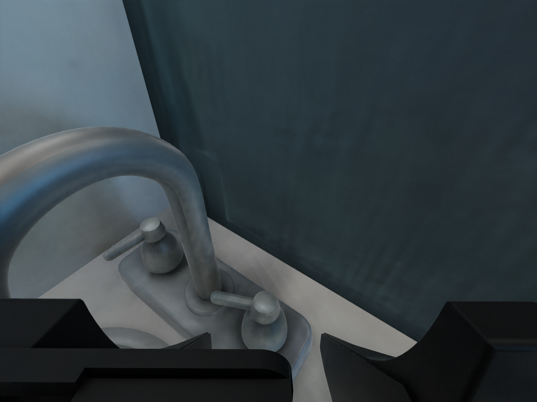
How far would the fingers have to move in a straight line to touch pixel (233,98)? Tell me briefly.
The fingertips are 16.0 cm from pixel (233,98).
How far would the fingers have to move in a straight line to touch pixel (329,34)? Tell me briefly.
The fingertips are 16.4 cm from pixel (329,34).
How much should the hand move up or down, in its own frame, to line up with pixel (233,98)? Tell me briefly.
Move the gripper 12.5 cm up.
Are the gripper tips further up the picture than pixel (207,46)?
No.
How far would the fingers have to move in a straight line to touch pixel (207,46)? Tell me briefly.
The fingertips are 19.0 cm from pixel (207,46).
